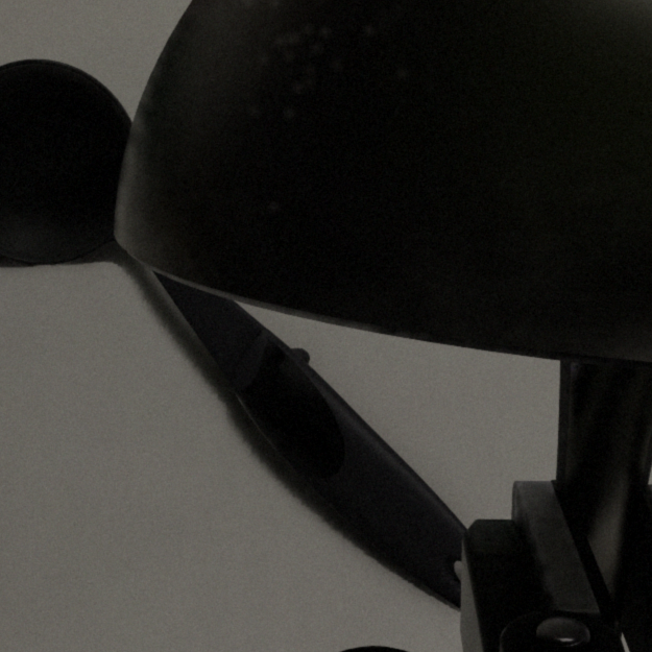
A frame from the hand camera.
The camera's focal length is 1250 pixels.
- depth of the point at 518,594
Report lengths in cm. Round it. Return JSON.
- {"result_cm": 14}
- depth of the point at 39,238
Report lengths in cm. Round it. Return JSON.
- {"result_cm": 59}
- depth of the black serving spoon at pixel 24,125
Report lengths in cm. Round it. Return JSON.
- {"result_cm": 59}
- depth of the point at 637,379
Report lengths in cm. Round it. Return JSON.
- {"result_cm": 15}
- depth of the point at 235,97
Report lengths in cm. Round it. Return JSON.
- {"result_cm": 7}
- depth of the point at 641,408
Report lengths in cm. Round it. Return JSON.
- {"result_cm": 15}
